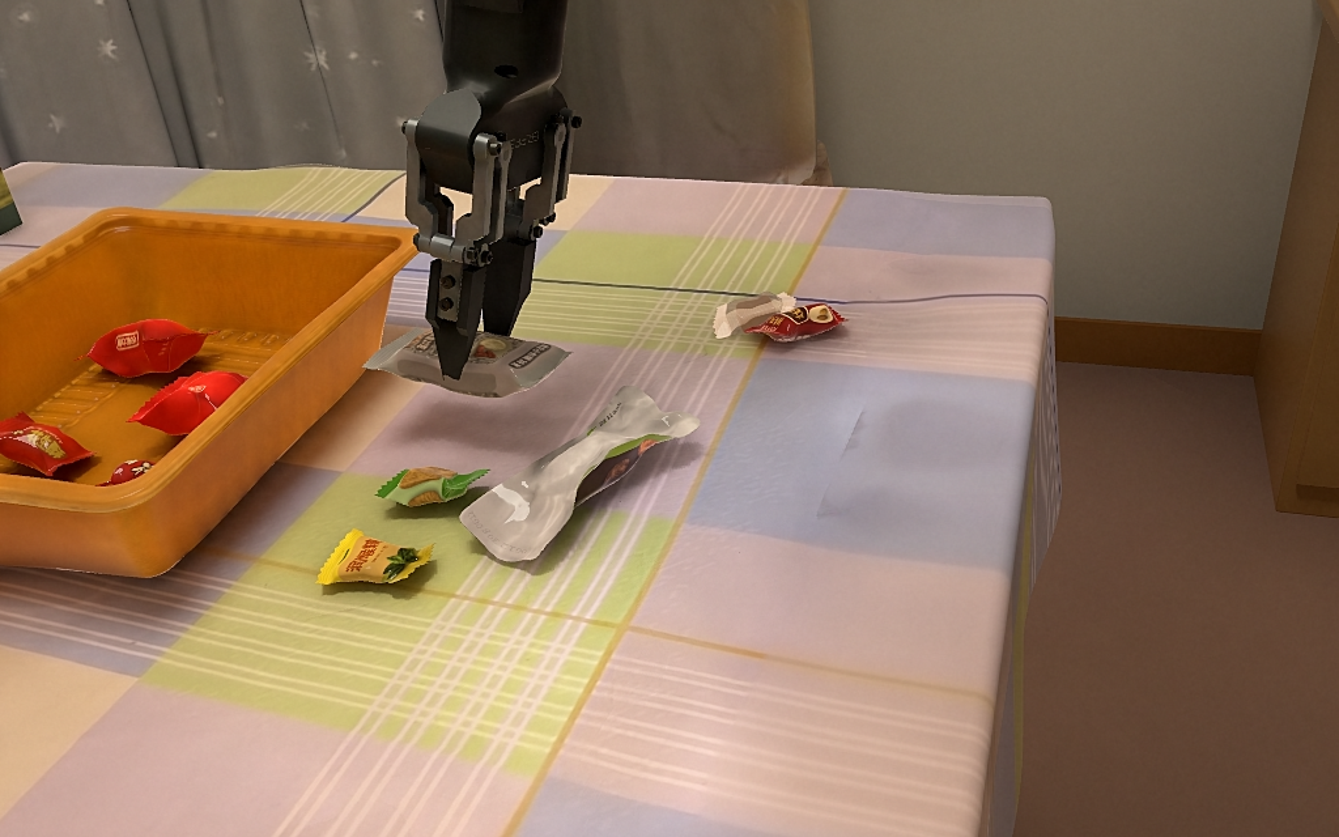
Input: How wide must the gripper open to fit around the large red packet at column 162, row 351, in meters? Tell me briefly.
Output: Around 0.03 m, I'd say.
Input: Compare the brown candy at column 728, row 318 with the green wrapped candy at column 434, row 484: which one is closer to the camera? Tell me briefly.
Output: That would be the green wrapped candy.
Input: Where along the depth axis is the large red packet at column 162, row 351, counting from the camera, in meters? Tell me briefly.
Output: Maybe 0.62 m.
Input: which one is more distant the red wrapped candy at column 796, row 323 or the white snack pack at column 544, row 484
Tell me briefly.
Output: The red wrapped candy is deeper.
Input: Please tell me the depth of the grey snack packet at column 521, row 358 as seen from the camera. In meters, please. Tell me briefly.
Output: The camera is 0.53 m from the grey snack packet at column 521, row 358.
